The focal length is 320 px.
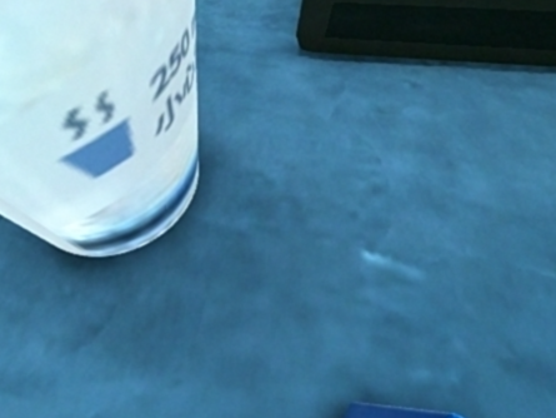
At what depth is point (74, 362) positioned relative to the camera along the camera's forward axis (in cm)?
7.0

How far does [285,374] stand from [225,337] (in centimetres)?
1.5

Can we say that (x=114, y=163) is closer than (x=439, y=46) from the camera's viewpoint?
Yes

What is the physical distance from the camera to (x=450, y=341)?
8.6 cm

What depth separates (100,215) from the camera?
0.060m

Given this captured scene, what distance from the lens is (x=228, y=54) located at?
0.128 meters

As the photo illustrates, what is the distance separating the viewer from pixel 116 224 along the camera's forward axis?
0.067m

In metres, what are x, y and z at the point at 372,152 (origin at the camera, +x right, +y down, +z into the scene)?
(0.028, -0.020, 0.110)

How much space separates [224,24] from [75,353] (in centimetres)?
14.0

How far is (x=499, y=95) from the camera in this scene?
0.424 feet

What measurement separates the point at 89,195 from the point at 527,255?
0.108 m

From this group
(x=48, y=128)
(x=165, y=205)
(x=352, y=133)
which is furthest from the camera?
(x=352, y=133)

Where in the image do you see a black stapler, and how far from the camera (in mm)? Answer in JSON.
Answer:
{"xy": [496, 14], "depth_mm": 120}

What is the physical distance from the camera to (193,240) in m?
0.088

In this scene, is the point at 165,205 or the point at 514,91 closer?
the point at 165,205

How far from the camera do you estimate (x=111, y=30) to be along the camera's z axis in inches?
1.27

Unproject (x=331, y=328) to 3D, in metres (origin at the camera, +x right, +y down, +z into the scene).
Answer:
(0.010, 0.027, 0.083)
